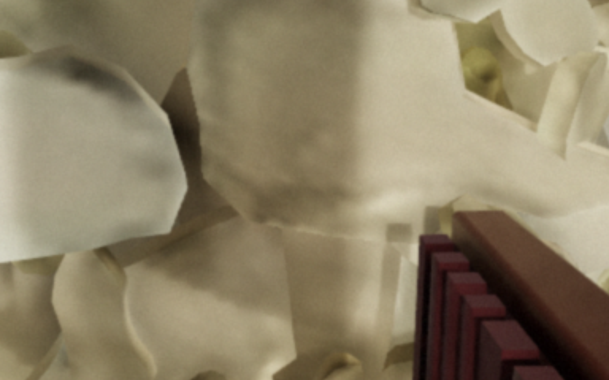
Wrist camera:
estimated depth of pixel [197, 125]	3.6 in.
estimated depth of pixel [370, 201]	3.5 in.
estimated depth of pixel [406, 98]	3.3 in.
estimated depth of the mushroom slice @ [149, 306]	3.8 in.
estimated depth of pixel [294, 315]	3.9 in.
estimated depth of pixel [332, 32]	3.3 in.
